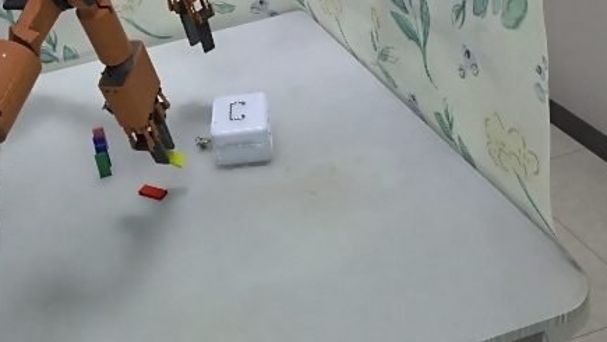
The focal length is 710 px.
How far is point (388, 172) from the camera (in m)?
1.03
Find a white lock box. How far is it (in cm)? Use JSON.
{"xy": [230, 117], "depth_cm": 111.7}
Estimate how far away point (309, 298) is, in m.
0.84
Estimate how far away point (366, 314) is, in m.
0.81
